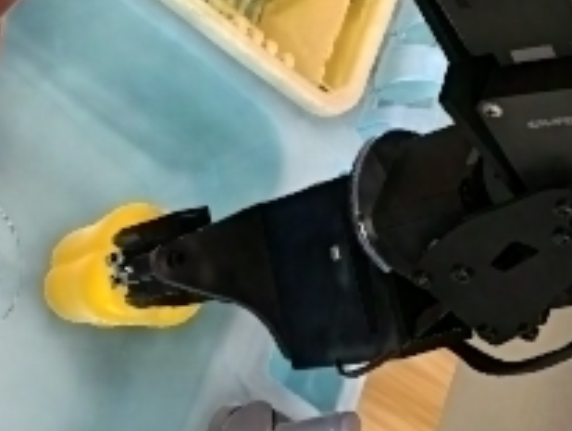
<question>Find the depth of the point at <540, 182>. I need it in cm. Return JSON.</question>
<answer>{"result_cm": 24.9}</answer>
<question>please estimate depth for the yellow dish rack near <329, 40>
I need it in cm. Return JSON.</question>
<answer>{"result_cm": 46.2}</answer>
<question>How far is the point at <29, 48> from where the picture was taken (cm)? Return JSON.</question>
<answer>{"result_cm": 44.5}</answer>
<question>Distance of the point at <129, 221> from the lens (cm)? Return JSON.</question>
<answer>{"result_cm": 39.9}</answer>
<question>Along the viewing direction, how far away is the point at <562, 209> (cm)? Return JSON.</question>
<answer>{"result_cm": 24.1}</answer>
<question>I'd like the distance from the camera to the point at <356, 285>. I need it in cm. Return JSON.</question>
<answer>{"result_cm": 30.3}</answer>
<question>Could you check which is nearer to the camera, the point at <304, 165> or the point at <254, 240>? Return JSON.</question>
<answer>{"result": "point at <254, 240>"}</answer>
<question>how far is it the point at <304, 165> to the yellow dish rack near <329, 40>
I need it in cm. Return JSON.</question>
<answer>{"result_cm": 5.3}</answer>
